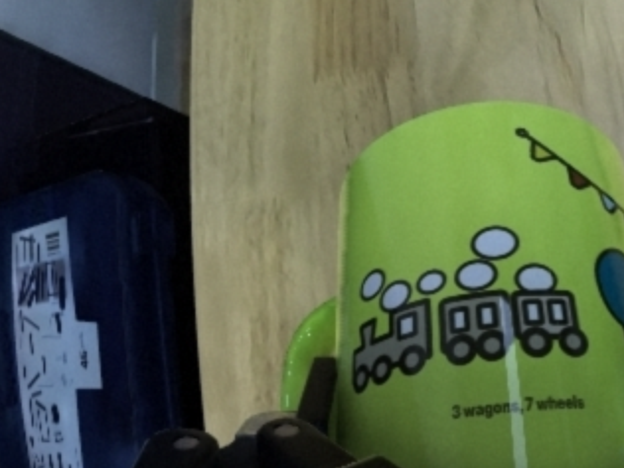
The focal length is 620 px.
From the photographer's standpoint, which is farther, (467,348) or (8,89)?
(8,89)

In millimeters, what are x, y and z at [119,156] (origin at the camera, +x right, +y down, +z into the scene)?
(-234, -93, 728)

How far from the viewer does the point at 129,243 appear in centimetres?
62.7

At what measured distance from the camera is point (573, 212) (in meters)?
0.126

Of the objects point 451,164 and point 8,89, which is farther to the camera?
point 8,89

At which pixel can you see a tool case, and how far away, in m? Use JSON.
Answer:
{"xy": [87, 354], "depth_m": 0.605}

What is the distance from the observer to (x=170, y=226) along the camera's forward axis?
0.665 meters

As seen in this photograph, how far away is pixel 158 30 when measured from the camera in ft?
3.916

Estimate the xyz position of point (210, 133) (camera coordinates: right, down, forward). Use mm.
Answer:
(-51, -49, 303)

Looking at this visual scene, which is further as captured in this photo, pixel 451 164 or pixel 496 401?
pixel 451 164

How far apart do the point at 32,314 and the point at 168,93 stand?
0.665m

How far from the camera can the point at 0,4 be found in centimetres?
83.6

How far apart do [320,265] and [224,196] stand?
61 mm

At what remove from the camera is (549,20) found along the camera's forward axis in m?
0.237

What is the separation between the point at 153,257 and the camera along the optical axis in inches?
25.15

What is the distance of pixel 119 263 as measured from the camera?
61.1 centimetres

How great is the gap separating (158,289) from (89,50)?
59.0 centimetres
